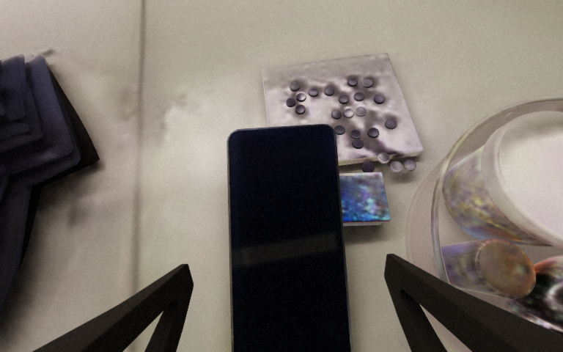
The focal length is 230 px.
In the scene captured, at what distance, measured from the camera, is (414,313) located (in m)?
0.088

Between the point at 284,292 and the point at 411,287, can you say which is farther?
the point at 284,292

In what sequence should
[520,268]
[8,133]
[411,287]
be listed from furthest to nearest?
[8,133] → [520,268] → [411,287]

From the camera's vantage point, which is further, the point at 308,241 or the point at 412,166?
the point at 412,166

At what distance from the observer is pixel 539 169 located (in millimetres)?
123

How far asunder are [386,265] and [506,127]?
0.367ft

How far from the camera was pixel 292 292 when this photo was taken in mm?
145

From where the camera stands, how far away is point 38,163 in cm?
16.8

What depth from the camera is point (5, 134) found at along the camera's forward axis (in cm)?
15.2

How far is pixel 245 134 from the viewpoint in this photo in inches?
6.20

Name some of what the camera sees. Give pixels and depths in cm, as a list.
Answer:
- small cylinder [513,279]: 12.0 cm
- black phone [282,178]: 15.3 cm

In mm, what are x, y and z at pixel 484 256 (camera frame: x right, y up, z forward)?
(110, -44, 124)

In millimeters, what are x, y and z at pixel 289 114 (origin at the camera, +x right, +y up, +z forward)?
(7, 54, 203)

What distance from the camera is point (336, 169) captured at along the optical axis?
0.152m

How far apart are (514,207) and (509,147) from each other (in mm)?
35

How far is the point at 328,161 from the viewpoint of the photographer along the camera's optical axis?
6.03 inches

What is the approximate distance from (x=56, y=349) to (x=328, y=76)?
0.231m
